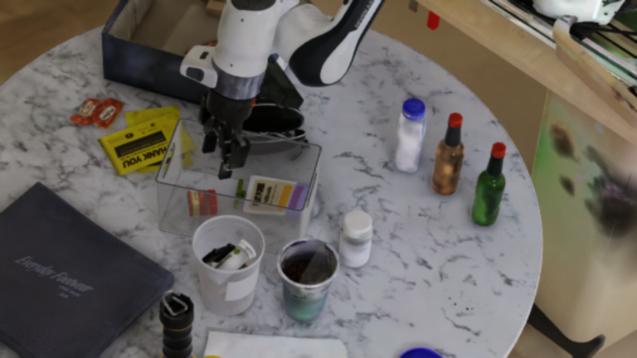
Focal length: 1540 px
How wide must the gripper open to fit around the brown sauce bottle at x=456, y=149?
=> Around 0.05 m.
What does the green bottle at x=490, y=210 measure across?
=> Around 0.05 m.
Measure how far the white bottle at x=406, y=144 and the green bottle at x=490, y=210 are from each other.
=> Around 0.19 m.
